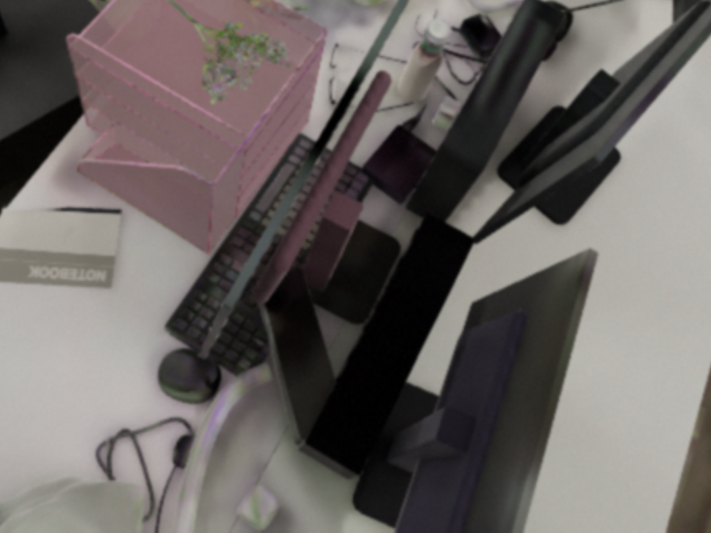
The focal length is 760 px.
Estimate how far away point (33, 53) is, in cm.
197.9
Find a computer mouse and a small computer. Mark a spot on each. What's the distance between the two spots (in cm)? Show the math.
Computer mouse: pixel (198, 373), depth ≈ 117.2 cm
Small computer: pixel (489, 109), depth ≈ 116.7 cm
Gap across the image ≈ 60.4 cm
Depth gap = 117.2 - 116.7 = 0.5 cm
Distance = sqrt(gap across the image^2 + depth gap^2) = sqrt(60.4^2 + 0.5^2) = 60.4 cm
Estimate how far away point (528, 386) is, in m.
0.857
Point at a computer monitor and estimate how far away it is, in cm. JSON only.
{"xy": [337, 276], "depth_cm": 127.1}
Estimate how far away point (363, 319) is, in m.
1.246
